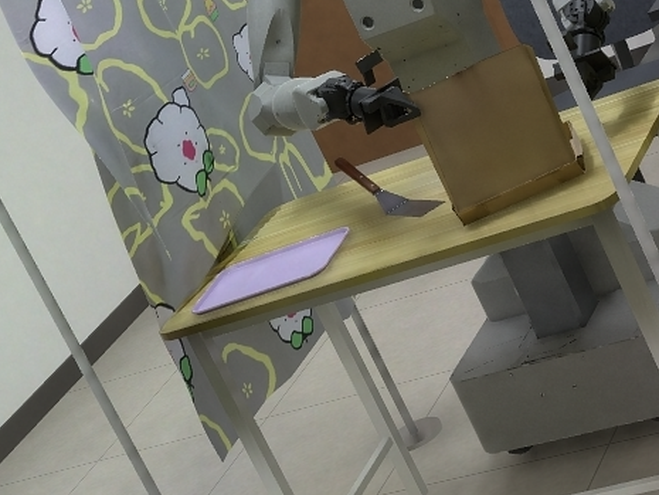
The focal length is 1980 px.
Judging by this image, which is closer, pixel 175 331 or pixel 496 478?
pixel 175 331

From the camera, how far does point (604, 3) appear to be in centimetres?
375.7

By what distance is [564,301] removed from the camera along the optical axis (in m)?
4.267

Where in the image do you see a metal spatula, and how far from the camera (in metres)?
(394, 207), 3.900 metres

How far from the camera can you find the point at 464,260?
359.0 cm

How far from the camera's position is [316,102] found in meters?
3.673

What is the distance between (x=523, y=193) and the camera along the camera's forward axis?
356.4cm

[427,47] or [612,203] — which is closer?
[612,203]

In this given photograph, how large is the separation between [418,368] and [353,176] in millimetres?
1334

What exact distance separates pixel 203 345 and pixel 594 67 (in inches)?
36.56

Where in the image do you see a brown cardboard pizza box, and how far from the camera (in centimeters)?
(476, 141), 354.1 centimeters

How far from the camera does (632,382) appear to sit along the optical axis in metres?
4.147

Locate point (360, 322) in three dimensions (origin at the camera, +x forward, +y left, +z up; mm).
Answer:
(4698, -74, -179)

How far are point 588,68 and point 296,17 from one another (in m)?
0.729

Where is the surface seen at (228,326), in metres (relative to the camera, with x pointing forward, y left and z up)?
(3.842, 0.196, -0.154)

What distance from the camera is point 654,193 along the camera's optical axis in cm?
443.6

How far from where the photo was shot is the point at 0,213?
145.24 inches

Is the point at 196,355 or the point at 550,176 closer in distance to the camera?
the point at 550,176

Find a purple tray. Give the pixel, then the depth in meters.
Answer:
[311, 256], 3.861 meters

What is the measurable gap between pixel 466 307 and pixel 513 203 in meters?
1.896
